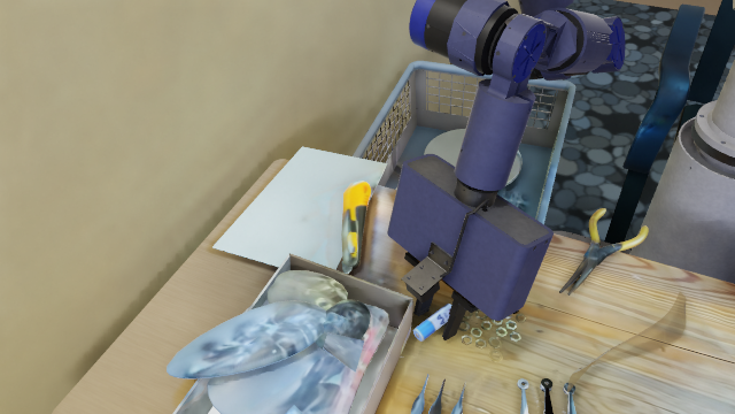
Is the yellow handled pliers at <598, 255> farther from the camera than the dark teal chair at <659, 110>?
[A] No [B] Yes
A
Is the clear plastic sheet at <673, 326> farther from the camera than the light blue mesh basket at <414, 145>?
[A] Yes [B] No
B
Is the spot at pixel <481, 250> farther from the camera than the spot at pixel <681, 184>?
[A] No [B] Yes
A
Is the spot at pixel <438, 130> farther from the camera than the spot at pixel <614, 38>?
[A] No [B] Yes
B
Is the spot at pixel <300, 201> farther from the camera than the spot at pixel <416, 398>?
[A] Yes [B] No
A
